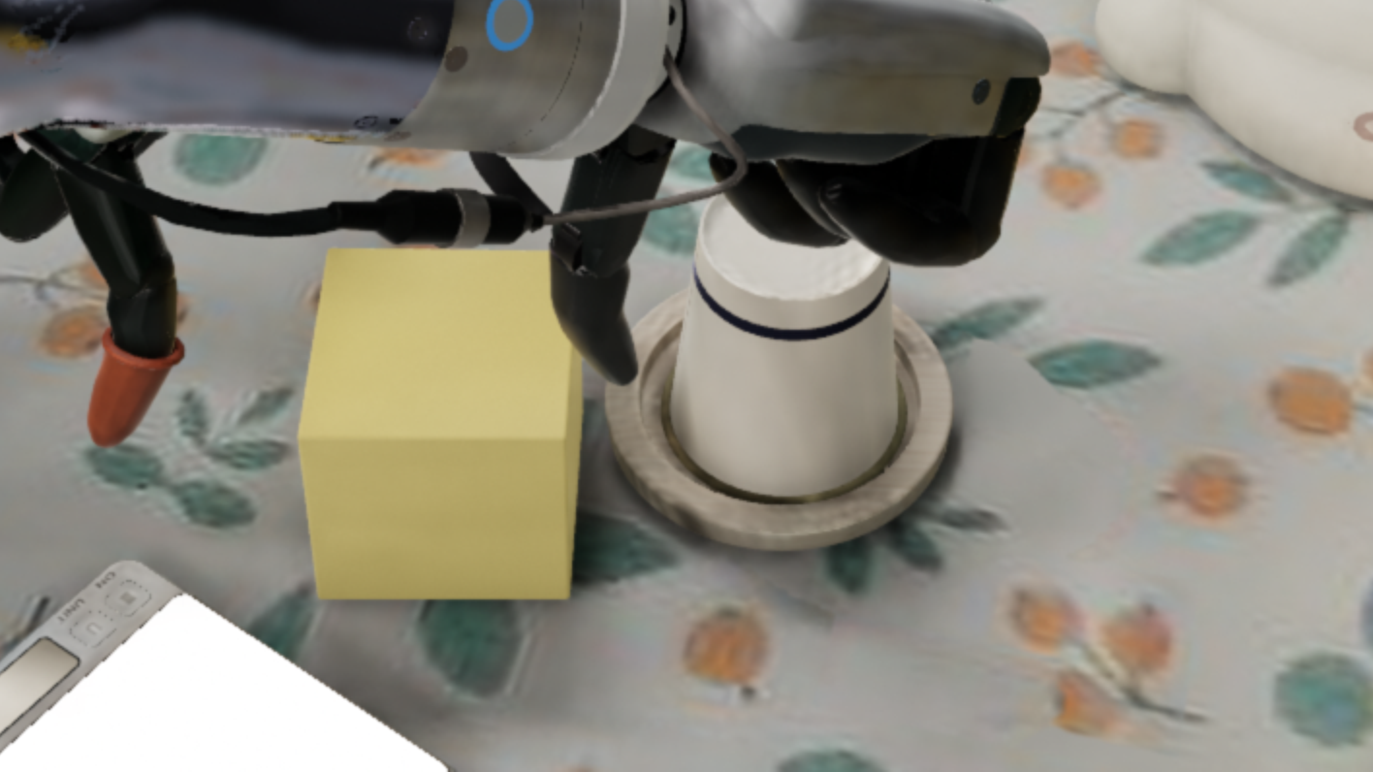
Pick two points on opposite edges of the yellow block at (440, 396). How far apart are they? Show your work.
Real size: about 9.7 cm
Edges: (440, 250), (440, 599)
Size in pixels = 599 - 250 = 349 px
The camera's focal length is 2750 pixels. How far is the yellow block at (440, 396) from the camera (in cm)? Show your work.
Distance from the camera = focal length * real size / size in pixels = 2750 * 9.7 / 349 = 76.4 cm
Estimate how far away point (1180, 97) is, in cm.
94.5
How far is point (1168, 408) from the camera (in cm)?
84.0
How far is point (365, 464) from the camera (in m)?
0.728
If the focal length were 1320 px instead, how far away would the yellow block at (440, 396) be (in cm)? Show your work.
Distance from the camera = focal length * real size / size in pixels = 1320 * 9.7 / 349 = 36.7 cm
